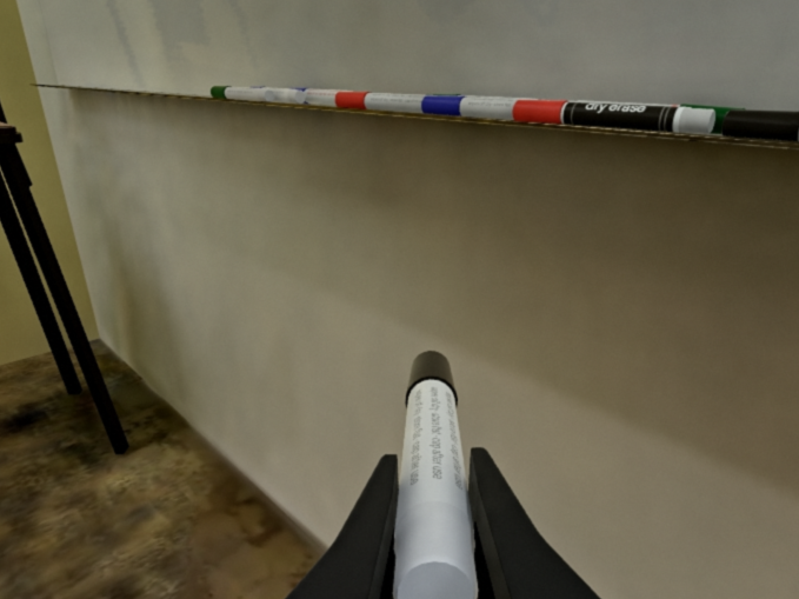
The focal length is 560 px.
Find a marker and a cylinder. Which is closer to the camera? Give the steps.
Marker: pixel (430, 518), depth ≈ 10.4 cm
Cylinder: pixel (774, 120), depth ≈ 30.5 cm
Comparison: 10.4 < 30.5
Answer: marker
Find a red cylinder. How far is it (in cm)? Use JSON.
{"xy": [544, 114], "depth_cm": 39.9}
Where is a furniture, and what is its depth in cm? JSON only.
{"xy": [19, 188], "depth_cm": 109.5}
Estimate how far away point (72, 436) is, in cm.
142.3
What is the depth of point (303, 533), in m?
1.13
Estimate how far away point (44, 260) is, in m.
1.16
